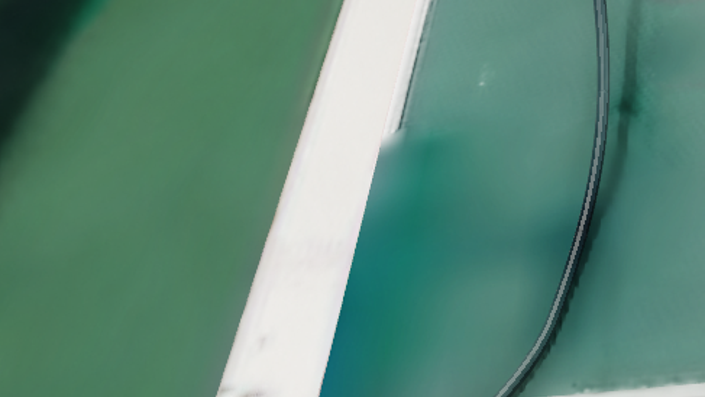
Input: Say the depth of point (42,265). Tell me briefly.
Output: Along the camera's viewing axis, point (42,265) is 0.549 m out.
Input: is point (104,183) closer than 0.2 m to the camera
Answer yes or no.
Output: no
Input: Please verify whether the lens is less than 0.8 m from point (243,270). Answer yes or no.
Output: yes
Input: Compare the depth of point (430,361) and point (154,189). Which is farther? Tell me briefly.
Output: Comparing point (154,189) and point (430,361), the more distant object is point (154,189).
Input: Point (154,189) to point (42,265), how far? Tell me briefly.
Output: The real-world distance between point (154,189) and point (42,265) is approximately 0.052 m.
